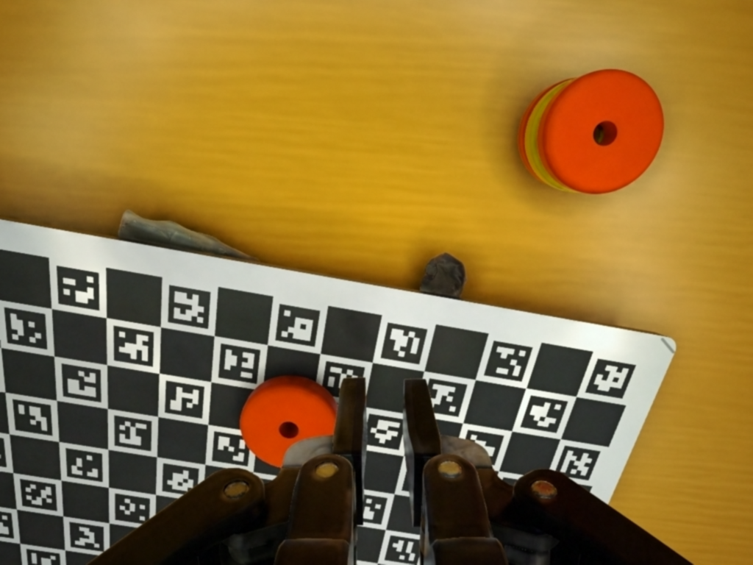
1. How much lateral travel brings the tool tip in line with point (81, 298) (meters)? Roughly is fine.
left: 0.11
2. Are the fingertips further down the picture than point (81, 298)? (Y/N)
Y.
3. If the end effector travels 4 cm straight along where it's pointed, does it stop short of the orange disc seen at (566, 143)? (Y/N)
N.
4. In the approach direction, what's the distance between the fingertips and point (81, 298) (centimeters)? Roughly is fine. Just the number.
3
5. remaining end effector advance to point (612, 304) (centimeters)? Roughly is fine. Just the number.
5
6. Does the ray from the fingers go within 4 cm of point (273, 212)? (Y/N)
N.
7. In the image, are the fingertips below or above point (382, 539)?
Above.
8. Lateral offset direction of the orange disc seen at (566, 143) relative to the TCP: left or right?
right
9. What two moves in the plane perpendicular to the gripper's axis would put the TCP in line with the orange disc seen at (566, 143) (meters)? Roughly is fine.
right: 0.06, up: 0.08
